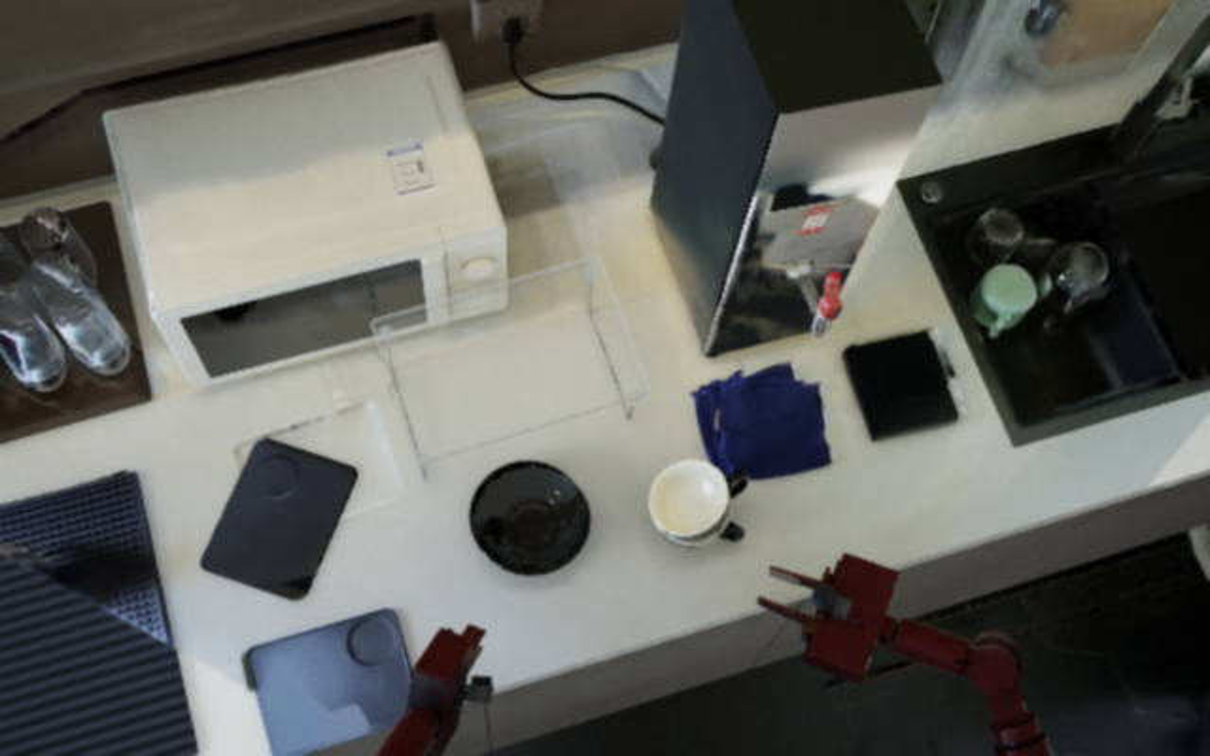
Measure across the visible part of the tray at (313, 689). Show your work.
True size ~ 19.4 cm
Edges: (259, 706), (409, 662)
Size in pixels = sqrt((409 - 259)**2 + (706 - 662)**2) = 156 px
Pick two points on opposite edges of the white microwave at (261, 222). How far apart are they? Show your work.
True size ~ 44.3 cm
Edges: (136, 253), (485, 168)
Size in pixels = sqrt((485 - 136)**2 + (253 - 168)**2) = 359 px
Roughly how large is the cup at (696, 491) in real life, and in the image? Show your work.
True size ~ 10.6 cm
Edges: (670, 534), (712, 465)
Size in pixels = sqrt((712 - 670)**2 + (534 - 465)**2) = 81 px
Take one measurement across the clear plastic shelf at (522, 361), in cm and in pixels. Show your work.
True size ~ 31.6 cm
Edges: (395, 401), (627, 330)
Size in pixels = sqrt((627 - 395)**2 + (401 - 330)**2) = 243 px
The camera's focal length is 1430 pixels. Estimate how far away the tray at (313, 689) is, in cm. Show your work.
Distance = focal length * true size / size in pixels = 1430 * 19.4 / 156 = 177.8 cm
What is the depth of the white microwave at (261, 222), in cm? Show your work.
Distance = focal length * true size / size in pixels = 1430 * 44.3 / 359 = 176.5 cm
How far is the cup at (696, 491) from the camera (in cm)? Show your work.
Distance = focal length * true size / size in pixels = 1430 * 10.6 / 81 = 187.1 cm
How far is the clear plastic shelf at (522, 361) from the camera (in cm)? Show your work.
Distance = focal length * true size / size in pixels = 1430 * 31.6 / 243 = 186.0 cm
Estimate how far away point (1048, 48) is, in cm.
215.4
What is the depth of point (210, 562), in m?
1.856
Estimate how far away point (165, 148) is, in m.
1.803
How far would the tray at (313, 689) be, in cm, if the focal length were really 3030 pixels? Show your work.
Distance = focal length * true size / size in pixels = 3030 * 19.4 / 156 = 376.8 cm
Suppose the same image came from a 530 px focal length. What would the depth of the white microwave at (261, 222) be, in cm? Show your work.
Distance = focal length * true size / size in pixels = 530 * 44.3 / 359 = 65.4 cm
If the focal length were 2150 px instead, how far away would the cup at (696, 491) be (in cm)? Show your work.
Distance = focal length * true size / size in pixels = 2150 * 10.6 / 81 = 281.4 cm
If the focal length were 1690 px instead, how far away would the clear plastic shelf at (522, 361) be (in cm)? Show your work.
Distance = focal length * true size / size in pixels = 1690 * 31.6 / 243 = 219.8 cm
